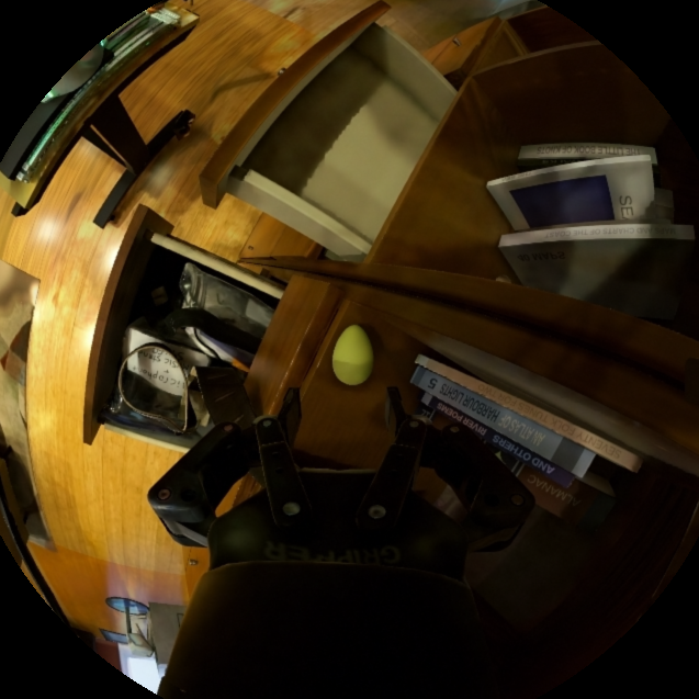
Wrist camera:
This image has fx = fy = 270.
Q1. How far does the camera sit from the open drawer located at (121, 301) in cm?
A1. 27.7 centimeters.

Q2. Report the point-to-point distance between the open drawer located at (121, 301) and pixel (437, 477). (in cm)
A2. 57.8 centimeters.

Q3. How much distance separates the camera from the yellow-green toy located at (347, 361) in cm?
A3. 22.7 centimeters.

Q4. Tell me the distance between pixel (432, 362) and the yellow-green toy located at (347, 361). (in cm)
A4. 10.9 centimeters.

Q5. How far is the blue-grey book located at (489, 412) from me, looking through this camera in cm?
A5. 22.3 centimeters.

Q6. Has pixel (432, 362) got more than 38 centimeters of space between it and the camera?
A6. No.

